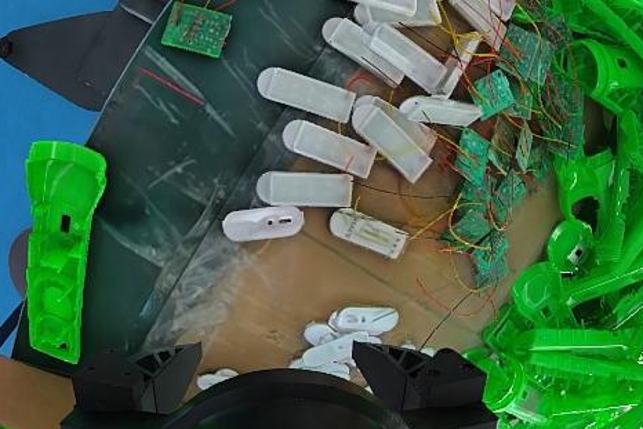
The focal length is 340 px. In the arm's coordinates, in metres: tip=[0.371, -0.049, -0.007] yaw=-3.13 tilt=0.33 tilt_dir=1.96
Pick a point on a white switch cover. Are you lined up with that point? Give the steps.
White switch cover: pixel (233, 229)
Where the gripper would land: (269, 306)
Gap right in the image ≈ -0.021 m
Gap up in the image ≈ 0.053 m
Image right, in the arm's axes = (cos(yaw), sin(yaw)) = (cos(-3.13), sin(-3.13)) = (-1.000, -0.012)
Image up, in the arm's axes = (-sin(yaw), cos(yaw)) = (0.012, -1.000)
Move = gap right × image right + gap up × image up = -0.021 × (-1.000, -0.012) + 0.053 × (0.012, -1.000) = (0.022, -0.053) m
New position = tip + move = (0.371, -0.049) + (0.022, -0.053) = (0.393, -0.102) m
Length of the move = √(0.022² + (-0.053)²) = 0.057 m
Lined up (within 0.02 m)? 0.057 ≥ 0.02, so no
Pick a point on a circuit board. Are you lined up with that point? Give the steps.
Circuit board: pixel (494, 244)
Where the gripper would land: (269, 306)
Gap right in the image ≈ 0.175 m
Gap up in the image ≈ 0.032 m
Image right, in the arm's axes = (cos(yaw), sin(yaw)) = (cos(-3.13), sin(-3.13)) = (-1.000, -0.012)
Image up, in the arm's axes = (-sin(yaw), cos(yaw)) = (0.012, -1.000)
Move = gap right × image right + gap up × image up = 0.175 × (-1.000, -0.012) + 0.032 × (0.012, -1.000) = (-0.175, -0.034) m
New position = tip + move = (0.371, -0.049) + (-0.175, -0.034) = (0.196, -0.083) m
Length of the move = √((-0.175)² + (-0.034)²) = 0.178 m
Lined up (within 0.02 m)? 0.178 ≥ 0.02, so no
